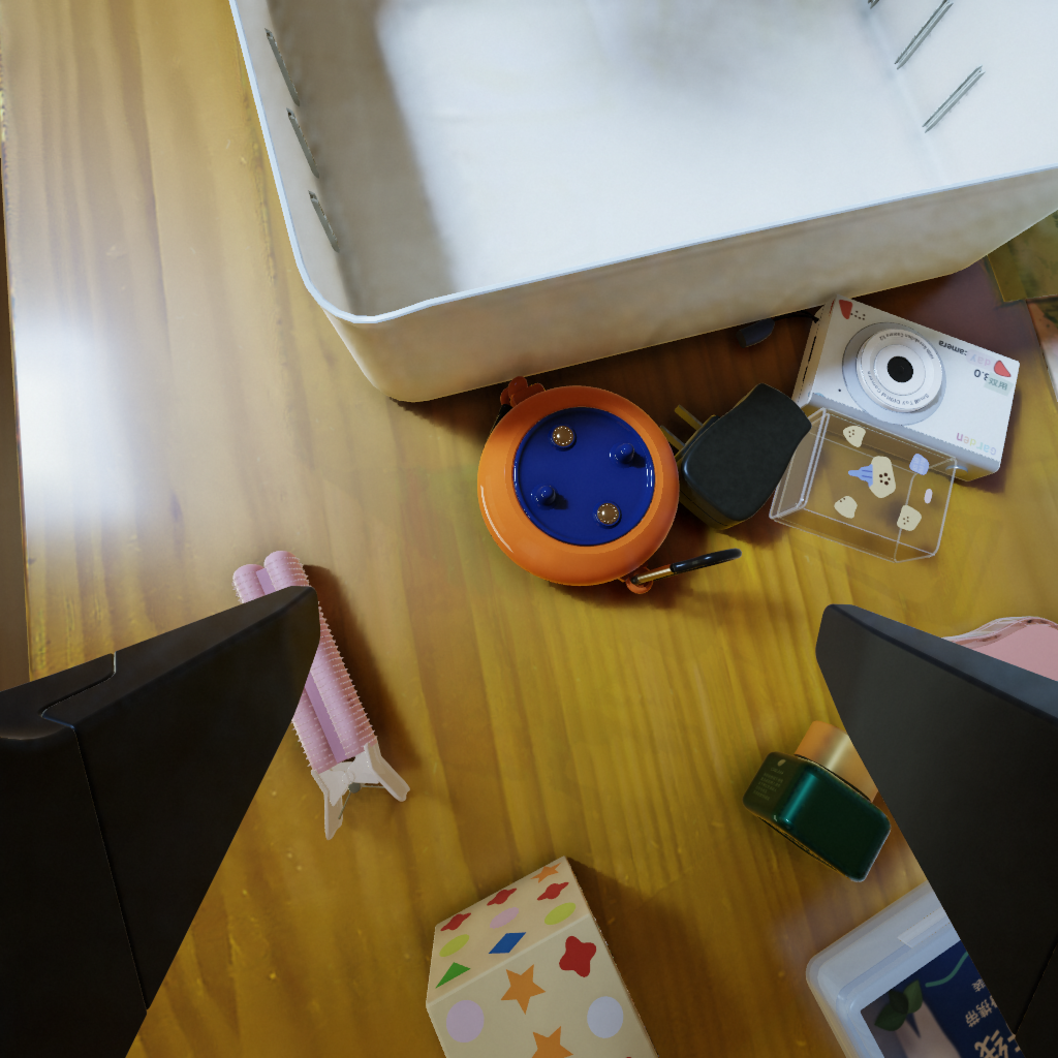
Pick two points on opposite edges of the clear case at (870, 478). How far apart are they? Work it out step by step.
Physical span ≈ 5.1 cm
Opposite edges: (847, 546), (888, 430)
Apparent span = sqrt((888 - 847)^2 + (546 - 430)^2) = 123 px
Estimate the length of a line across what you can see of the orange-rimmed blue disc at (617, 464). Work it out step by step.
Physical span ≈ 7.5 cm
Opposite edges: (599, 583), (627, 399)
Apparent span = sqrt((627 - 599)^2 + (583 - 399)^2) = 186 px
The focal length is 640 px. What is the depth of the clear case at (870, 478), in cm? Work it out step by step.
Distance = focal length * physical span / apparent span = 640 * 5.1 / 123 = 26.5 cm
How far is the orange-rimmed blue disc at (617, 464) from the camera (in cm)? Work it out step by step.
Distance = focal length * physical span / apparent span = 640 * 7.5 / 186 = 25.8 cm
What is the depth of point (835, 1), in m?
0.341
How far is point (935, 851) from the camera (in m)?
0.081
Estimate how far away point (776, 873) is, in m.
0.259
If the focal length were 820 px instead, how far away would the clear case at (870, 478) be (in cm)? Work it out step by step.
Distance = focal length * physical span / apparent span = 820 * 5.1 / 123 = 34.0 cm
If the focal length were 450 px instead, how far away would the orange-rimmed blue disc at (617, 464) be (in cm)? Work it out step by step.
Distance = focal length * physical span / apparent span = 450 * 7.5 / 186 = 18.1 cm
